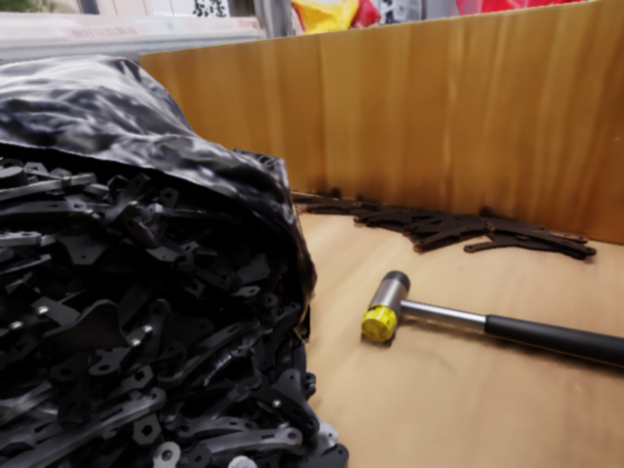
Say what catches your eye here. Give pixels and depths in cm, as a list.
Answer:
- small hammer (399, 283): 28.8 cm
- dark brown flat bars (563, 245): 34.3 cm
- black flat bracket (289, 426): 18.2 cm
- flat linkage (14, 173): 14.9 cm

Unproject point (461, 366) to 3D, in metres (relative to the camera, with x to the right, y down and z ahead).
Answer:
(0.095, 0.084, 0.240)

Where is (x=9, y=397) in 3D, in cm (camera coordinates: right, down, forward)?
(-10.2, 5.5, 12.8)

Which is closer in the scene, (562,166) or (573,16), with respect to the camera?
(573,16)

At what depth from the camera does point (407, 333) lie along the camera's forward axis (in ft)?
0.887

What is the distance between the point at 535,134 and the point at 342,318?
0.253 metres

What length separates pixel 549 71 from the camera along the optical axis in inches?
13.03

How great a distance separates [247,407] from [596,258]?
0.327 m

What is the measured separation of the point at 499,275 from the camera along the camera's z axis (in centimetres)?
32.5

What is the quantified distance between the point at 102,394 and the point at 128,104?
169 millimetres

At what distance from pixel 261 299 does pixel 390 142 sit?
0.296 meters

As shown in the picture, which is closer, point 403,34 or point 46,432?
point 46,432

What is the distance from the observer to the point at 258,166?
23.3 centimetres

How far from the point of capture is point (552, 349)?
9.28 inches

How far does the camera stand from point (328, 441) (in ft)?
0.622

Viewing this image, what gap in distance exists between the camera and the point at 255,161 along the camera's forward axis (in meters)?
0.238

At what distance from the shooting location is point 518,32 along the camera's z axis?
333 mm

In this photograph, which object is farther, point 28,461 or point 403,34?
point 403,34
